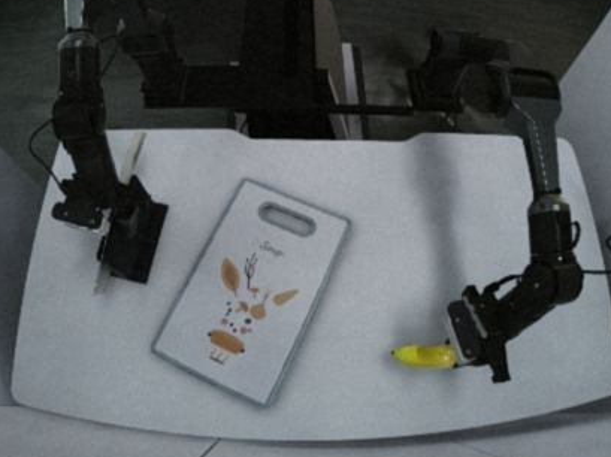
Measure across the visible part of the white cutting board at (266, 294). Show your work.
True size ≈ 22.4 cm
Endpoints: (196, 259), (311, 317)
Size in the image = √((311 − 196)² + (317 − 259)²) = 129 px
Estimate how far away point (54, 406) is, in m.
0.61
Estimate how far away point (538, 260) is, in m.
0.43
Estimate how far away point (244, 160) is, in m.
0.84
